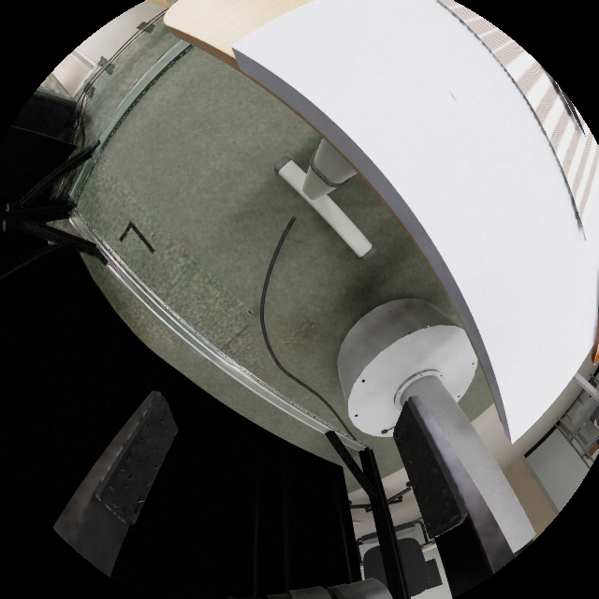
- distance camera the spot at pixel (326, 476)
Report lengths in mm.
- 1091 millimeters
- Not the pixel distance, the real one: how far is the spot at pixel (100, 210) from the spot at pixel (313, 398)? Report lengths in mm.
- 1274 millimeters
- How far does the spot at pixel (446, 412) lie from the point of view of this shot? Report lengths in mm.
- 481 millimeters
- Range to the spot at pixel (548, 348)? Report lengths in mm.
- 125 millimeters
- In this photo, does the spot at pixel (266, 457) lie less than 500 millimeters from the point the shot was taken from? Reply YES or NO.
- NO
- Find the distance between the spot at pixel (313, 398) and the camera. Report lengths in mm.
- 1013 millimeters
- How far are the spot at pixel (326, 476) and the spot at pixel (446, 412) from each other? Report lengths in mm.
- 996 millimeters
